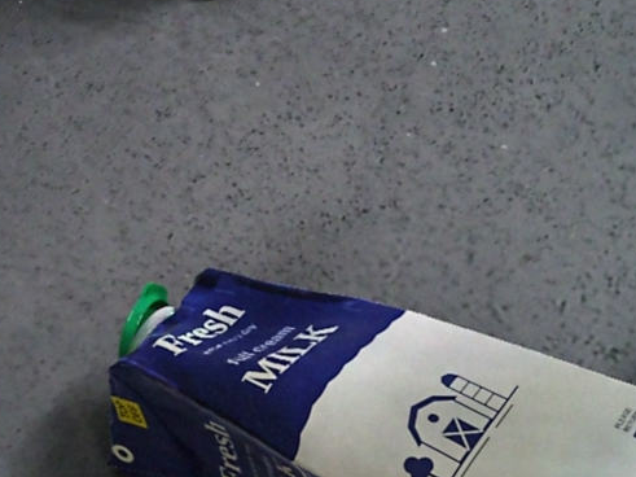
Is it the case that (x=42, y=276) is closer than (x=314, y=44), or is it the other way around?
(x=42, y=276)

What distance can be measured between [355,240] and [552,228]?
7.8 centimetres

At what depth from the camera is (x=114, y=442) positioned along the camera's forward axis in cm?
47.6

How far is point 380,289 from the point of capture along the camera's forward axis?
1.745 feet

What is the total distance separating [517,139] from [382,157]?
5.7 cm

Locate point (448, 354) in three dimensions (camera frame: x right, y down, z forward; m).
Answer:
(0.040, 0.035, 0.414)

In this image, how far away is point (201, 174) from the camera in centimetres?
59.2

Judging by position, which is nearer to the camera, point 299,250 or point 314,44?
point 299,250

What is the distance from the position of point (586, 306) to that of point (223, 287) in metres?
0.14

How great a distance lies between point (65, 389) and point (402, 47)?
0.23 m

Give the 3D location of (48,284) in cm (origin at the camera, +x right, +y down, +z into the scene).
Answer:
(-11.3, 1.9, 56.0)

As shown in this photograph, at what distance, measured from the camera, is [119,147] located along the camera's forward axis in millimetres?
612

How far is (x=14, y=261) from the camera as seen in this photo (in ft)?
1.88

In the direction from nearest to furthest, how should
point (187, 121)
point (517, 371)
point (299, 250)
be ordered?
point (517, 371), point (299, 250), point (187, 121)

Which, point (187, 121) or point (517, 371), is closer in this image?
point (517, 371)

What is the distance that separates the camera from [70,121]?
2.066 ft

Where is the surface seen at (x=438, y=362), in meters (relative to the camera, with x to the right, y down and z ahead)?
(0.036, 0.037, 0.411)

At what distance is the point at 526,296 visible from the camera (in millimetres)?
519

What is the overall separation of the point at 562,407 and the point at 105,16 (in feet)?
1.22

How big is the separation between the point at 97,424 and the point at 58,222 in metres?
0.11

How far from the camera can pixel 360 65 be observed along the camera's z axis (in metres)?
0.62

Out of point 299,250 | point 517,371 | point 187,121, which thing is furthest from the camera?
point 187,121

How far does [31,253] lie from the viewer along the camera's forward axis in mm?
574
